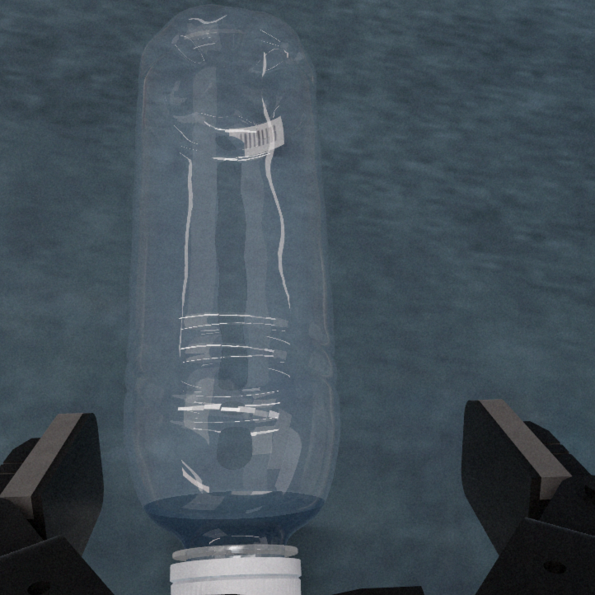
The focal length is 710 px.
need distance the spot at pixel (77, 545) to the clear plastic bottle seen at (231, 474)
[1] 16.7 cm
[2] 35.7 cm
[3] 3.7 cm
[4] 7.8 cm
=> 3
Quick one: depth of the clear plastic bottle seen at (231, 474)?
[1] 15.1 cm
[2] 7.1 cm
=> 1
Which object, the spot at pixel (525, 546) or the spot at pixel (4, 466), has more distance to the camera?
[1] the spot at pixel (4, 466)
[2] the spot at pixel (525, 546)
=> 1
